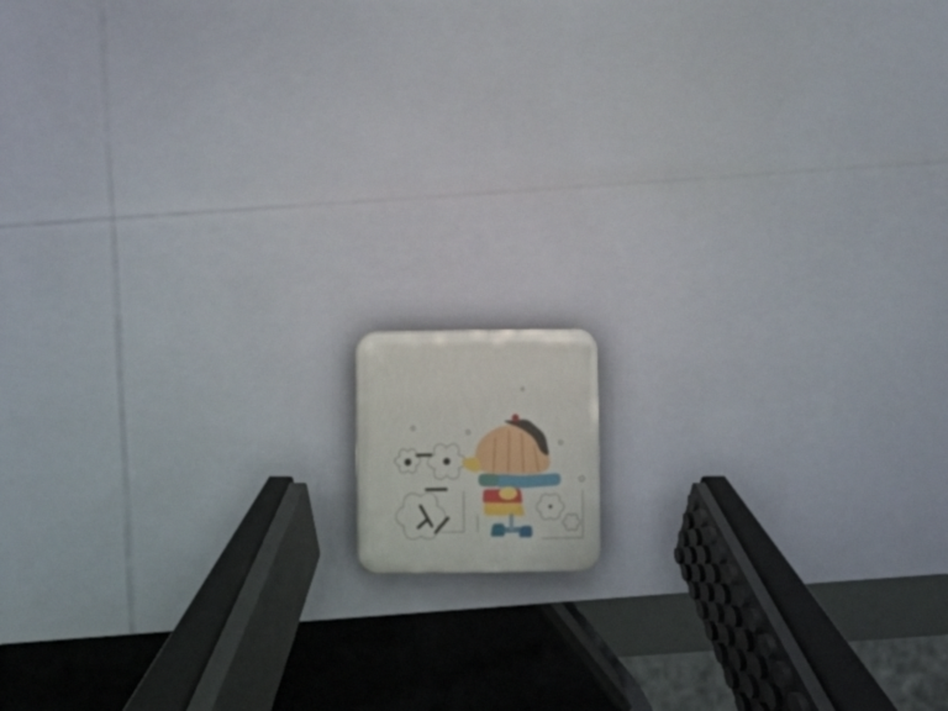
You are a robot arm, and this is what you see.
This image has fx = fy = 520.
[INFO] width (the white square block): 0.057 m
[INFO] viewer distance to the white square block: 0.121 m
